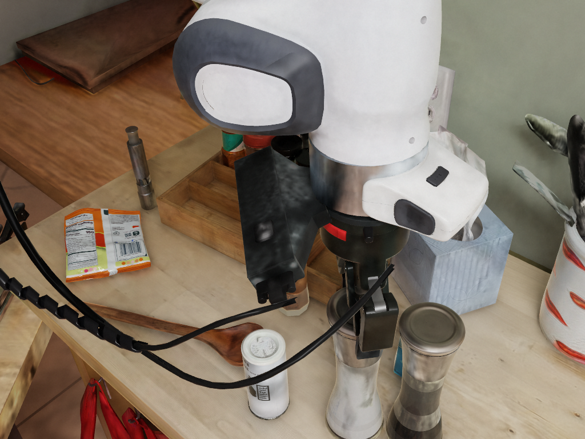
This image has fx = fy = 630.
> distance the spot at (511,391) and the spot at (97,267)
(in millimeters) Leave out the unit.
605
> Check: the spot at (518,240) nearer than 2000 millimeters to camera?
yes
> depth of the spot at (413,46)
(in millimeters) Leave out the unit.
381
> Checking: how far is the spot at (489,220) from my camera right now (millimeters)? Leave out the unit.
826
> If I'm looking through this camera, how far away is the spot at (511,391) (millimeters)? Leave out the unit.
781
